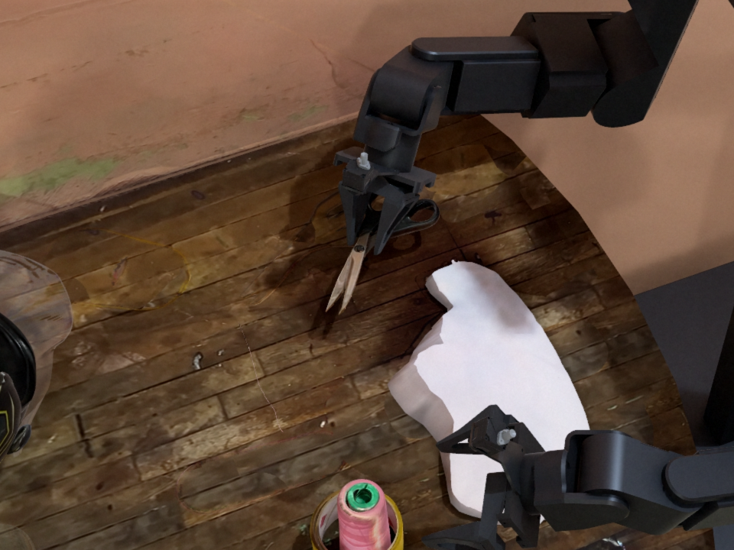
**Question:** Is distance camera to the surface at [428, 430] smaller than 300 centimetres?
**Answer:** Yes

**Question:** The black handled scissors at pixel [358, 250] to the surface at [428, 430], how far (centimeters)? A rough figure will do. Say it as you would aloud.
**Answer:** Twenty-two centimetres

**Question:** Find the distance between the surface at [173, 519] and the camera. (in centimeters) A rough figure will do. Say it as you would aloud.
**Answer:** One hundred seventy-four centimetres

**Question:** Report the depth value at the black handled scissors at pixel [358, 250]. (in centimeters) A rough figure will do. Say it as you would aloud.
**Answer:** One hundred eighty-six centimetres

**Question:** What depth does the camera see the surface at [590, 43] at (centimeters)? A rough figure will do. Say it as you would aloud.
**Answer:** One hundred ninety-one centimetres

